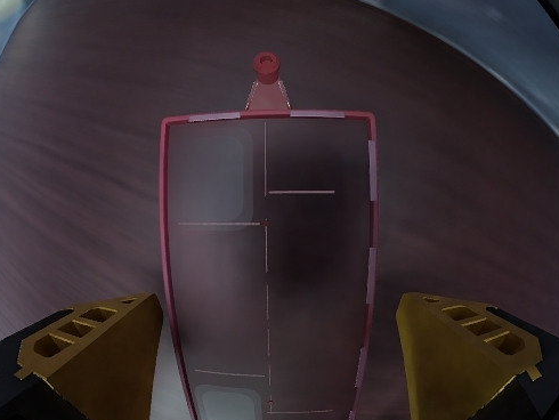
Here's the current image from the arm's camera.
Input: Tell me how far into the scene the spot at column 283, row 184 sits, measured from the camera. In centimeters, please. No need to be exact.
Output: It's 8 centimeters away.
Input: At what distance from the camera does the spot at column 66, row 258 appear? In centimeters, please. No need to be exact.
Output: About 13 centimeters.
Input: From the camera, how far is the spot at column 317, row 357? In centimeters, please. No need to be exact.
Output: About 8 centimeters from the camera.
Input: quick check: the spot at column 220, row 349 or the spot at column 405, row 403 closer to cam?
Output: the spot at column 220, row 349
